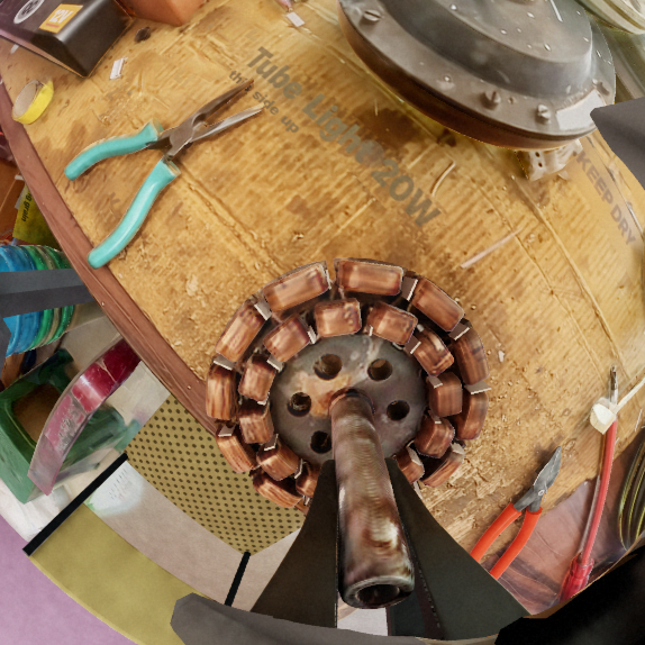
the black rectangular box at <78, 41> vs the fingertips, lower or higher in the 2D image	Higher.
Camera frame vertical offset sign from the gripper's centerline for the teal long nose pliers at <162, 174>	Up.
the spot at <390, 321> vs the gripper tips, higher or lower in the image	Higher.
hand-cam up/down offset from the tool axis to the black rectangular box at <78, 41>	223 mm up.
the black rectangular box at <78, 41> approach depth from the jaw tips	164 mm.
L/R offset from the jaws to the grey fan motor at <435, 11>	44 mm right.
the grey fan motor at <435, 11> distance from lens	108 mm.
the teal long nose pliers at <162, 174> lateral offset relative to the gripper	118 mm left.
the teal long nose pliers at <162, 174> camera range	183 mm.
